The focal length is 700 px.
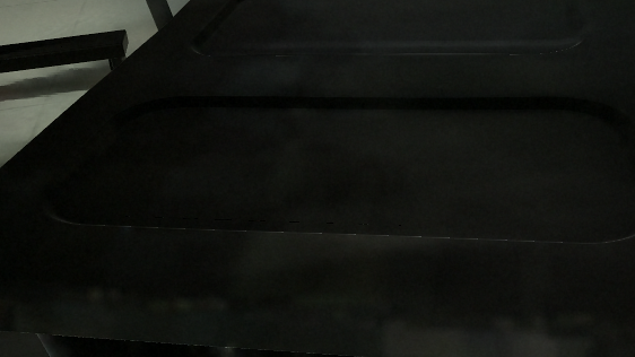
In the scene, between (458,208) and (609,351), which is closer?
(609,351)

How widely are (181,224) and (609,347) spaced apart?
0.213 metres

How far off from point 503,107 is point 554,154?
7.0 centimetres

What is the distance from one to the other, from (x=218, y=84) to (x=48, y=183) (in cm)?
15.6

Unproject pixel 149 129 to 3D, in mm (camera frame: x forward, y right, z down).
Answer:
(474, -113, -33)

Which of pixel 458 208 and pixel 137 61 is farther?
pixel 137 61

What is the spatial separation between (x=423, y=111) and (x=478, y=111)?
0.036m

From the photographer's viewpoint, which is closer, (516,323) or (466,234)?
(516,323)

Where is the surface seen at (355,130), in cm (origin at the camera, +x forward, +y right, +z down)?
(44.6, 2.4, -3.1)

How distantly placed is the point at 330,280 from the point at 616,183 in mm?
166

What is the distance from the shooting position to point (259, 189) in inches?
15.43

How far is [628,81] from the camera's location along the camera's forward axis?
45.8 centimetres

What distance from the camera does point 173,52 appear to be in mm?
595

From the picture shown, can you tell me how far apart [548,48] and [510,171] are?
0.669ft

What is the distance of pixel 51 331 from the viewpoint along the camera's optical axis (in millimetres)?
329

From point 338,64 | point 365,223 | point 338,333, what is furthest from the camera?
point 338,64

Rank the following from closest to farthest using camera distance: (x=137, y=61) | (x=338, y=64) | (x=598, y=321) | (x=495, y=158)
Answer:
(x=598, y=321), (x=495, y=158), (x=338, y=64), (x=137, y=61)

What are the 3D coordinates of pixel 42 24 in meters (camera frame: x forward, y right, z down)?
(1.559, -0.608, -0.341)

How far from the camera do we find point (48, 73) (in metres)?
1.314

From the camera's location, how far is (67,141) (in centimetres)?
45.7

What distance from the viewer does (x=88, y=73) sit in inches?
51.11

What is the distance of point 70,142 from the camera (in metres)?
0.455

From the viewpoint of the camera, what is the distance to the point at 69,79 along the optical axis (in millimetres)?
1283
